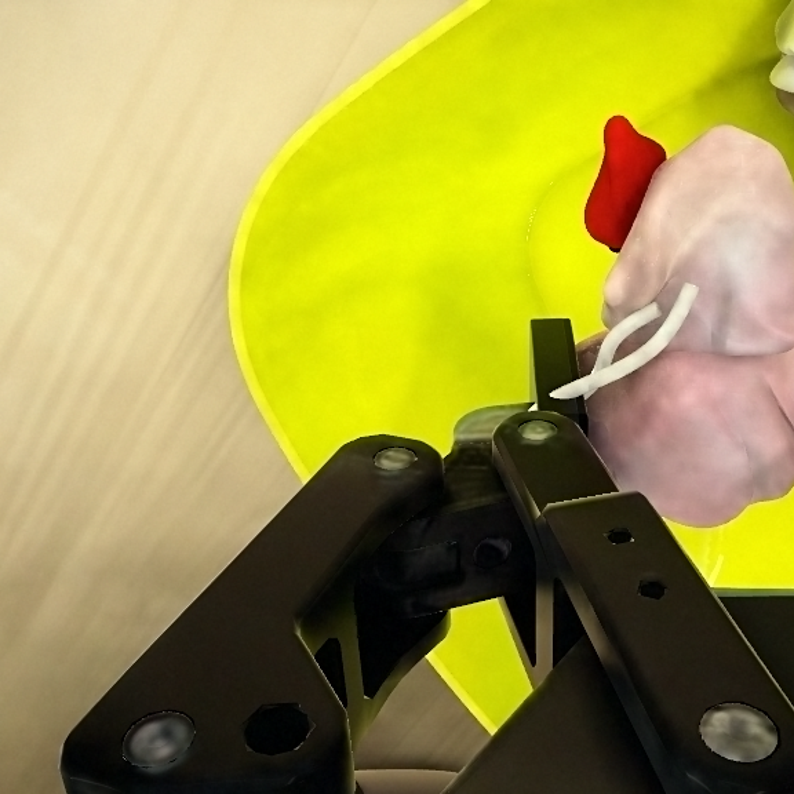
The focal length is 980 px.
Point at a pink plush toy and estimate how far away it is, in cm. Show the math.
Location: (660, 385)
Edge pixels: (666, 518), (738, 128)
Size in pixels = √((738 − 666)² + (518 − 128)²) = 397 px
Real size ≈ 6.1 cm
Distance from the camera = focal length × real size ÷ size in pixels = 980 × 6.1 ÷ 397 = 15.1 cm
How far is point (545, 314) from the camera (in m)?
0.263
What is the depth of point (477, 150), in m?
0.223
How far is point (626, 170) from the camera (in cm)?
14.4
